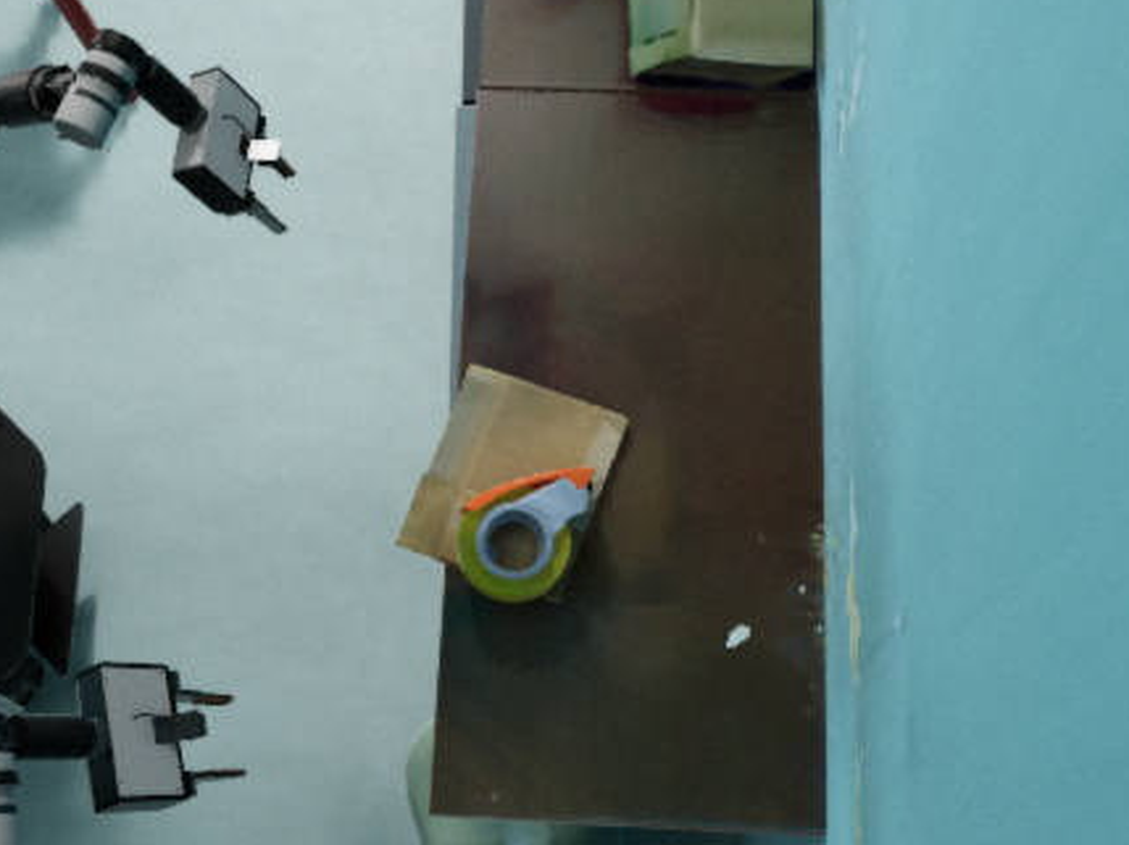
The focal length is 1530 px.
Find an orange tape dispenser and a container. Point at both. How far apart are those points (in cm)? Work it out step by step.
Orange tape dispenser: pixel (575, 485), depth: about 163.2 cm
Container: pixel (677, 19), depth: about 183.0 cm
Difference across the image: about 57.4 cm
Depth difference = 183.0 - 163.2 = 19.8 cm
Straight-line distance = sqrt(difference across the image^2 + depth difference^2) = sqrt(57.4^2 + 19.8^2) = 60.7 cm
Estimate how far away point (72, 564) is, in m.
2.339
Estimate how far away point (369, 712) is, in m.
2.401
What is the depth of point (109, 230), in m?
2.663
